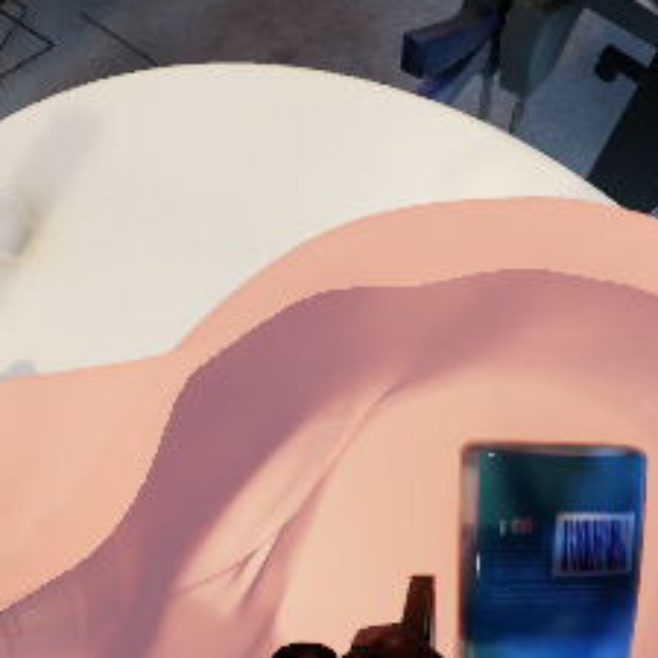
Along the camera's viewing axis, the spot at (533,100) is 1313 mm out.
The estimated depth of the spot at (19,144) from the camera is 256 mm.
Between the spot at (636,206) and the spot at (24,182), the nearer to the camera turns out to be the spot at (24,182).
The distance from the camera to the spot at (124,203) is 228 mm.
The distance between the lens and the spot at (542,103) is 1306 mm.
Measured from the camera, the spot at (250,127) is 221 mm away.
